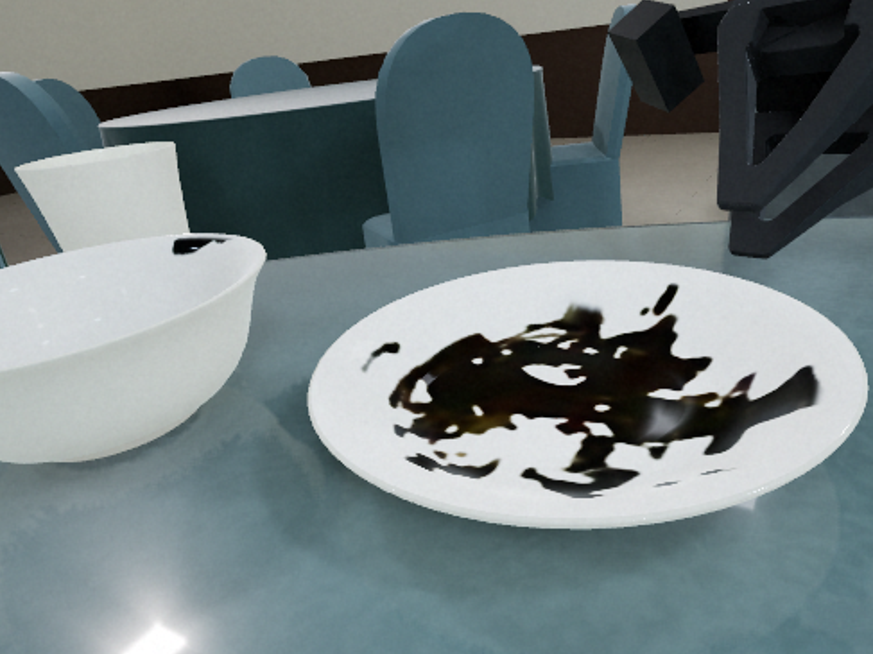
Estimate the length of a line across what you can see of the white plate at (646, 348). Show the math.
True size ≈ 13.3 cm
Edges: (308, 395), (867, 395)
Size in the image = 867 − 308 = 559 px
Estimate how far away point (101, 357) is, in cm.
15.0
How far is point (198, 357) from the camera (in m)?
0.175
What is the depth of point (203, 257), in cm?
23.3
